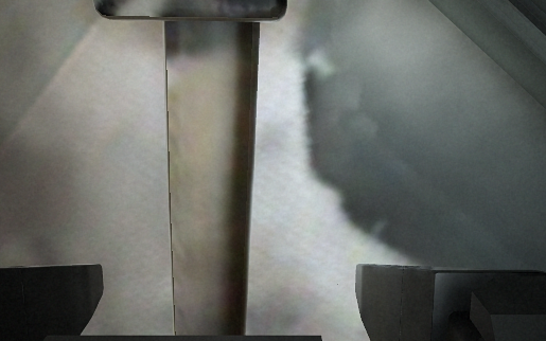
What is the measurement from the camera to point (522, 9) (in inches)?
7.06

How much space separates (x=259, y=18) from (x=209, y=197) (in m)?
0.064

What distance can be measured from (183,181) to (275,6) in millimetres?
68

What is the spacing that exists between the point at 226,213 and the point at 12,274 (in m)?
0.084

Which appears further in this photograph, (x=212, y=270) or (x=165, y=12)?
(x=212, y=270)

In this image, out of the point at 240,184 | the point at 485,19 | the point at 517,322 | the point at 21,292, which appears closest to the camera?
the point at 517,322

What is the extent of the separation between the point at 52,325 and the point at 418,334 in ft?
0.325

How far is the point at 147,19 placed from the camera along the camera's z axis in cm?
19.7

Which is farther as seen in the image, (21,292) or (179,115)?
(179,115)

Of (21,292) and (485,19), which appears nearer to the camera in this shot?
(21,292)

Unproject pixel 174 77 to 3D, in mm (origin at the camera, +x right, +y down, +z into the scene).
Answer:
(-34, -32, 205)

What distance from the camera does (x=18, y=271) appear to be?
14.8 cm

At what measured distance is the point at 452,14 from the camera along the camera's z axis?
0.211 meters

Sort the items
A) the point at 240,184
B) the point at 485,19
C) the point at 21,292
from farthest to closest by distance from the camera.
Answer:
the point at 240,184
the point at 485,19
the point at 21,292

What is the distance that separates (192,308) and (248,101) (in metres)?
0.080

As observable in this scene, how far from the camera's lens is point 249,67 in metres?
0.205

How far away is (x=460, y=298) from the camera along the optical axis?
129 millimetres

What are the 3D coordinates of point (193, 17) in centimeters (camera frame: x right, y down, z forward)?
(-2.6, -5.0, 19.4)

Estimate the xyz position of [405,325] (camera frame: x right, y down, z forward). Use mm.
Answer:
(33, 39, 148)

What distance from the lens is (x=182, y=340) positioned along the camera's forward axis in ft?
0.335

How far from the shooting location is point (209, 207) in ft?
0.697

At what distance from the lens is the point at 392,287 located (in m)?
0.157

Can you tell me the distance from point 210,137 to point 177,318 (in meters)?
0.073
